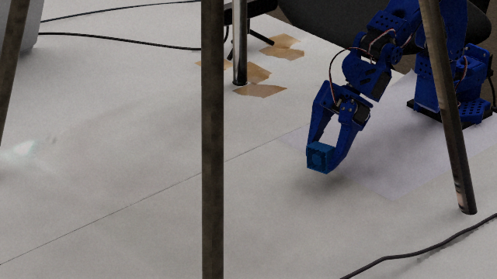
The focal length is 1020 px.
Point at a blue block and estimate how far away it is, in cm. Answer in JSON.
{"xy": [320, 160], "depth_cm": 130.4}
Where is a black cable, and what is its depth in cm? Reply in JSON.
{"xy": [488, 218], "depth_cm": 126.8}
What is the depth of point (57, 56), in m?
1.643
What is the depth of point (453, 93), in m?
1.209
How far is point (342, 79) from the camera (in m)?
1.601
